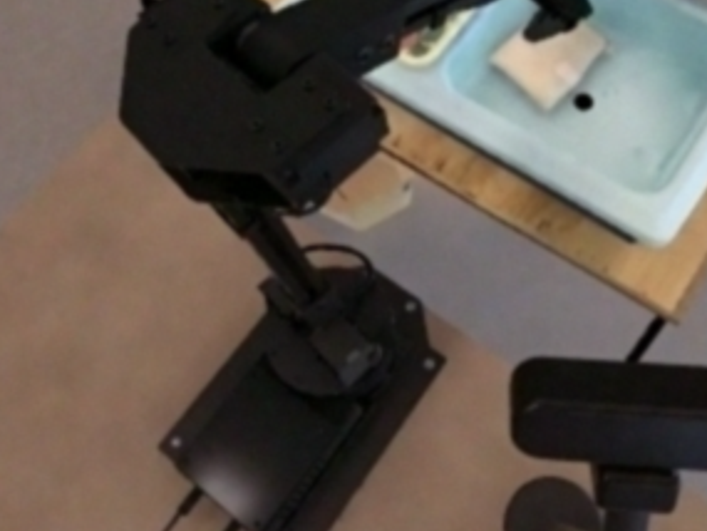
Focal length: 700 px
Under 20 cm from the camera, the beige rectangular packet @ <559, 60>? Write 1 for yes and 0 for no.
0

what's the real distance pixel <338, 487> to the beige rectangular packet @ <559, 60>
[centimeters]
Around 40.6 cm.

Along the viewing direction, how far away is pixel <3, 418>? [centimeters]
66.5 cm.

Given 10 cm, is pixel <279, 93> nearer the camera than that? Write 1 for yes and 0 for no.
0

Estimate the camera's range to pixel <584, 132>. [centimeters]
I'd estimate 58.7 cm.

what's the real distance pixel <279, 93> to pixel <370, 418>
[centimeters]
The distance is about 39.4 cm.

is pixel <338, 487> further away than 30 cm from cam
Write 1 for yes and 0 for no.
1

